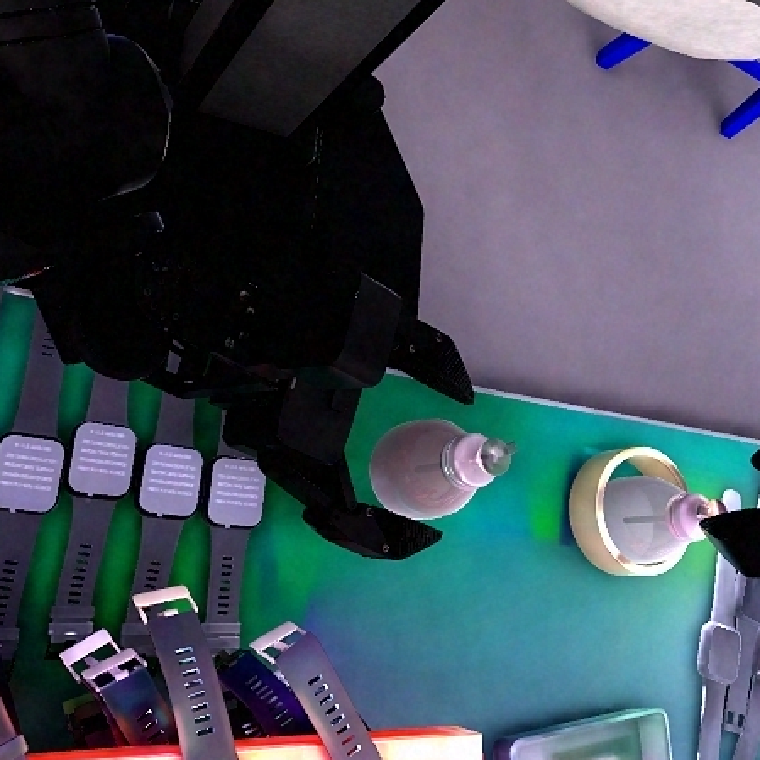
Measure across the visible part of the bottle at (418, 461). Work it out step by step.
Actual size ≈ 6.5 cm
Edges: (413, 421), (427, 519)
Apparent size = sqrt((427 - 413)^2 + (519 - 421)^2) = 99 px
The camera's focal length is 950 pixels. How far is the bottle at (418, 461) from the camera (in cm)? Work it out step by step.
Distance = focal length * actual size / apparent size = 950 * 6.5 / 99 = 62.4 cm
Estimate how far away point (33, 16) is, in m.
0.406
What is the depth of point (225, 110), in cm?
99.8
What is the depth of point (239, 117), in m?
1.011
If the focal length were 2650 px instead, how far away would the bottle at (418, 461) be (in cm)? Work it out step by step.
Distance = focal length * actual size / apparent size = 2650 * 6.5 / 99 = 174.0 cm
